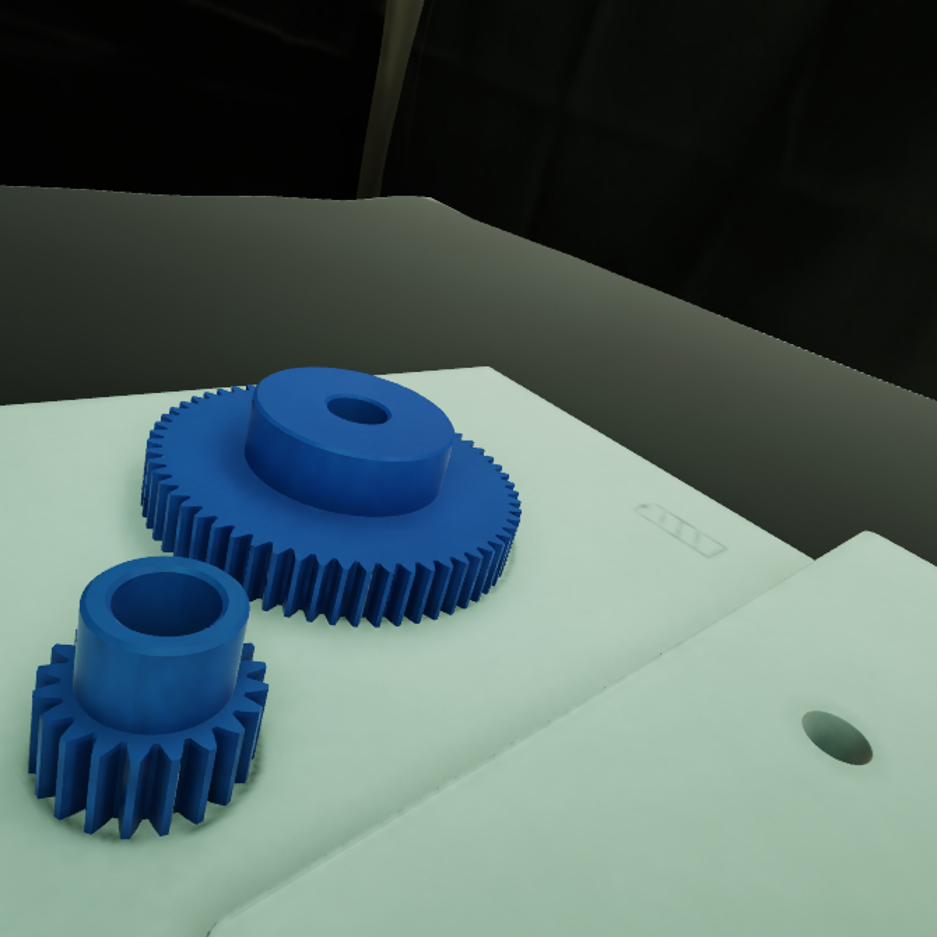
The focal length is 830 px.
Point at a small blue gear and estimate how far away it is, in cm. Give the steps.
Position in the image: (185, 666)
Opposite edges: (142, 820), (158, 556)
Size in the image = √((158 − 142)² + (820 − 556)²) = 264 px
Real size ≈ 2.6 cm
Depth = focal length × real size / size in the image = 830 × 2.6 / 264 = 8.2 cm
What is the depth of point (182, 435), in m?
0.134
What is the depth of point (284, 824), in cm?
8.7
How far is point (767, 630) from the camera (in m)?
0.124
